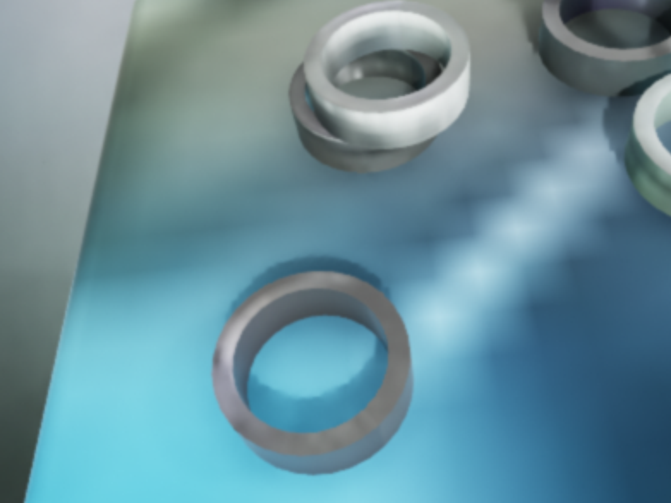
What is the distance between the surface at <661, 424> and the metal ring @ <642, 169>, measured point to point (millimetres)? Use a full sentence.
The distance of the surface at <661, 424> from the metal ring @ <642, 169> is about 76 mm.
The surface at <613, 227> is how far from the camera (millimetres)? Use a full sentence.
In this image, the depth of the surface at <613, 227> is roughly 208 mm.
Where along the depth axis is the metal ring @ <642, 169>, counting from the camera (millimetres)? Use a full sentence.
The distance from the camera to the metal ring @ <642, 169> is 207 mm.
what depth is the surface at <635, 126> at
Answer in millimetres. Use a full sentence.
Looking through the camera, the surface at <635, 126> is about 208 mm away.
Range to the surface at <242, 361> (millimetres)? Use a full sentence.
Measured from the camera, the surface at <242, 361> is 192 mm away.
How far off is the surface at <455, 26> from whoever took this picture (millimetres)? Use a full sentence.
From the viewpoint of this photo, the surface at <455, 26> is 222 mm away.
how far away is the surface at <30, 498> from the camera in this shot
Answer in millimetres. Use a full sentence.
From the look of it, the surface at <30, 498> is 190 mm from the camera.
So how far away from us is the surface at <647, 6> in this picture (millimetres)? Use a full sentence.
Seen from the camera, the surface at <647, 6> lies at a depth of 254 mm.
